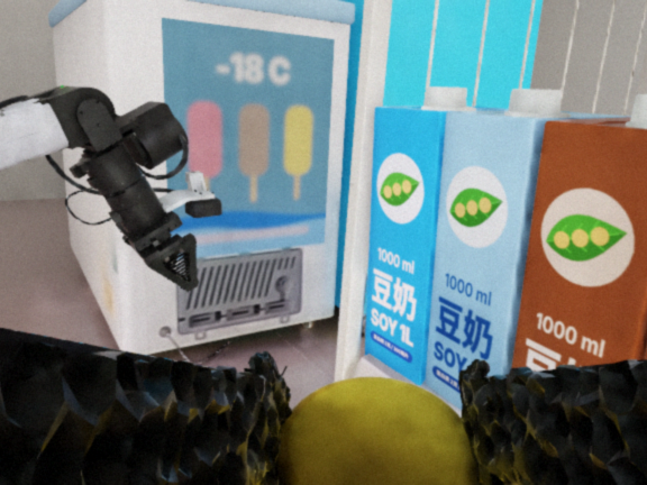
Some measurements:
**Question:** Quick one: the blue carton at (406, 186) nearer the lens than the spot at (639, 332)? (Y/N)
**Answer:** N

**Question:** Quick one: the spot at (201, 285) nearer the lens than the spot at (108, 74)? (Y/N)
**Answer:** N

**Question:** Quick one: the spot at (317, 472) nearer the lens than the spot at (279, 24)? (Y/N)
**Answer:** Y

**Question:** At what distance from the camera does the spot at (248, 238) appear? A rough figure will do.
**Answer:** about 1.33 m

**Question:** Tell me the distance from the camera to the spot at (320, 63). A rough figure will do.
**Answer:** about 1.31 m

**Question:** I'd like to know the distance between the spot at (317, 472) and the blue carton at (406, 186). A rough figure will do.
**Answer:** about 0.28 m

